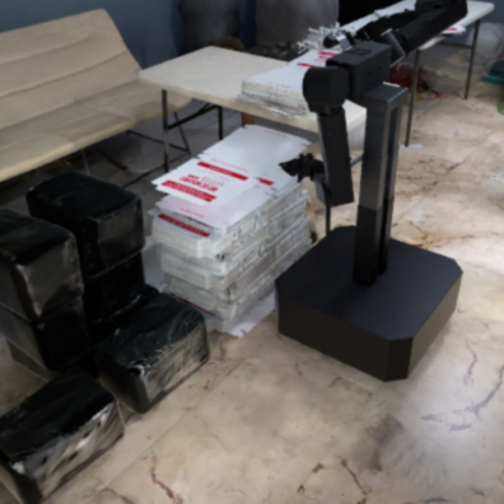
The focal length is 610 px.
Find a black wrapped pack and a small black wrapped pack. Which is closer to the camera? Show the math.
Black wrapped pack: pixel (148, 337), depth ≈ 220.1 cm
Small black wrapped pack: pixel (38, 424), depth ≈ 188.5 cm
Comparison: 188.5 < 220.1
Closer: small black wrapped pack
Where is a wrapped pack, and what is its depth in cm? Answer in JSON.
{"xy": [19, 271], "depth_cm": 186.0}
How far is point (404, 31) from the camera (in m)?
2.19
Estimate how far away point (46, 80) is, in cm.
357.6
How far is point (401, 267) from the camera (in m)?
2.51
